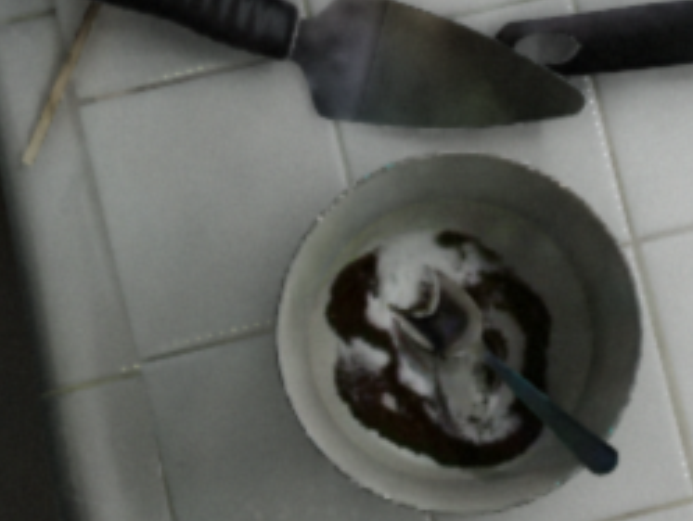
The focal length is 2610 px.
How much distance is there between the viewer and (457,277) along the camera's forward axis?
1.09m

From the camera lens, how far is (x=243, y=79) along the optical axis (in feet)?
3.61

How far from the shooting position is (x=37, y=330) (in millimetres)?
1086

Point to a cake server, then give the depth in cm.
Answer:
[374, 73], 110.0 cm

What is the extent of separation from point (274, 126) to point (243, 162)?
0.066ft

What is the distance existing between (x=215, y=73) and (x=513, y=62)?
12.5cm

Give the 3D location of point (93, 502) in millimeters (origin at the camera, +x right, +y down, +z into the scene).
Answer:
(-104, 100, 1078)

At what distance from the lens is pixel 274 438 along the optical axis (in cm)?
108.6

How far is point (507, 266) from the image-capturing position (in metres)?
1.09

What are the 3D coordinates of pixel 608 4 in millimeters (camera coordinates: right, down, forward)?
(112, -109, 1109)

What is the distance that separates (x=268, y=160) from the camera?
1.10 meters

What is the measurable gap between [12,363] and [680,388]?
1001mm

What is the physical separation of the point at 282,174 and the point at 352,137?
0.109 feet

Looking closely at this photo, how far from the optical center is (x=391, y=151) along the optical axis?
43.29 inches

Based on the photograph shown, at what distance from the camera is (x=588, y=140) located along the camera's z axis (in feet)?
3.62
